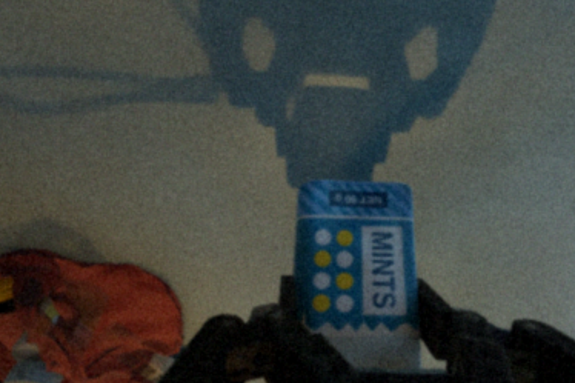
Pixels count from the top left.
the orange plastic bag at x=100, y=366 lateral displacement from the gripper axis: left by 0.212m
the orange plastic bag at x=100, y=366 ahead of fingertips along the approach axis: 0.110m
